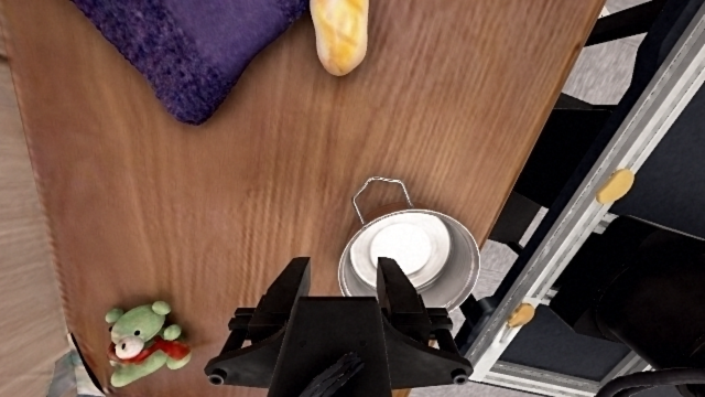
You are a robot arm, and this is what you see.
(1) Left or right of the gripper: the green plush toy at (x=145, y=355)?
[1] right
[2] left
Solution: 2
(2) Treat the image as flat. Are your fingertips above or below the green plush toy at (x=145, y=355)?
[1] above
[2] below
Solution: 1
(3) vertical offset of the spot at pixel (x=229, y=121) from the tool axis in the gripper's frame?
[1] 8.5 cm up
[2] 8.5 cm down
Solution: 1
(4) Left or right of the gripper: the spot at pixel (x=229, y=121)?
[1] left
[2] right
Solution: 1
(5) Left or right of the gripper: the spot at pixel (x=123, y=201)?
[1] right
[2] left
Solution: 2
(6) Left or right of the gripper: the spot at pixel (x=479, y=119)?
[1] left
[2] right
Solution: 2
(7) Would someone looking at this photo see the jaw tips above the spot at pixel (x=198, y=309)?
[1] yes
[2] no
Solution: 1
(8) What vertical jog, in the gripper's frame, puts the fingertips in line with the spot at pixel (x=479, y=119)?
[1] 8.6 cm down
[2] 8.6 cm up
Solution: 2
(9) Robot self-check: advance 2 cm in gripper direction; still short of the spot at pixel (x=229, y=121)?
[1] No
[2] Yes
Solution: 2
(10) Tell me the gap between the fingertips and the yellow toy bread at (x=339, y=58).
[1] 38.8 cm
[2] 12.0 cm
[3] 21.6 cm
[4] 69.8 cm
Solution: 2
